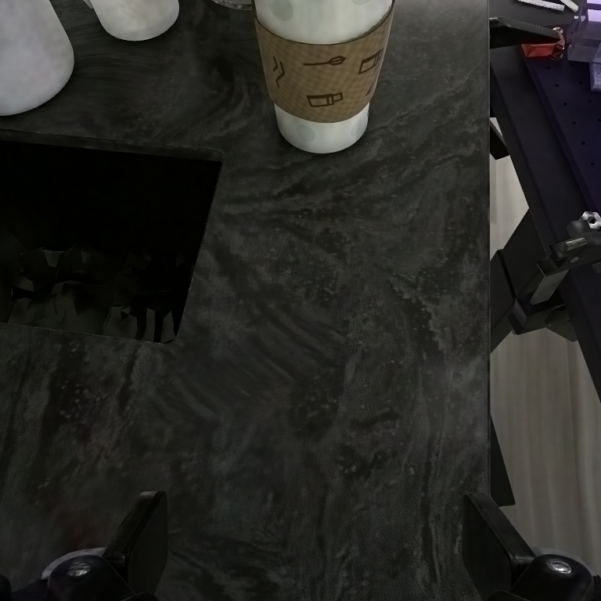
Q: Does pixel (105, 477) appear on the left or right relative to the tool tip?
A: left
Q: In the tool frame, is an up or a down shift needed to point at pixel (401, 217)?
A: up
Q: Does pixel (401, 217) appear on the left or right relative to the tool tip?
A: right
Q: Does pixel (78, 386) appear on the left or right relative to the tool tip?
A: left
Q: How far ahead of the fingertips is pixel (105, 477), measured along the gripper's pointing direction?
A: approx. 10.6 centimetres
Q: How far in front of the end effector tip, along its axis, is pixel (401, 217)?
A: approx. 17.9 centimetres
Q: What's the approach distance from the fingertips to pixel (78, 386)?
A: approx. 13.0 centimetres
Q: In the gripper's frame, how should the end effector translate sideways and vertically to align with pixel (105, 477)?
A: left 10.6 centimetres, then down 3.6 centimetres
